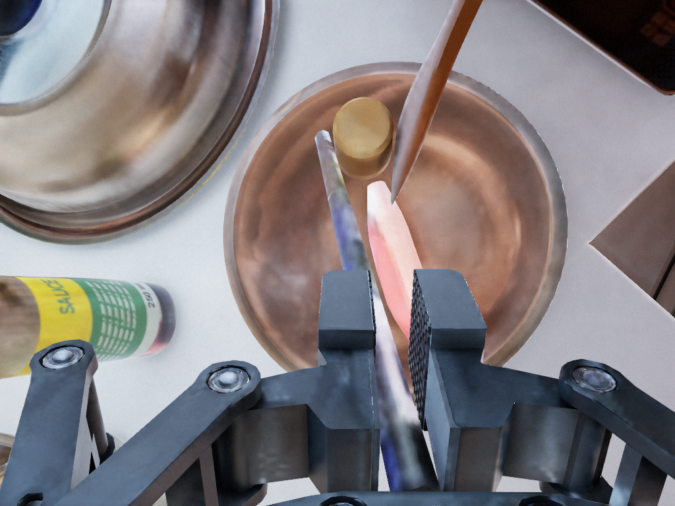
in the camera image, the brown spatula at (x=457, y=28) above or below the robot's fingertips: above
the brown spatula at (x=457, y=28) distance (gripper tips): 14.2 centimeters
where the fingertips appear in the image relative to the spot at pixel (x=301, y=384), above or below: above
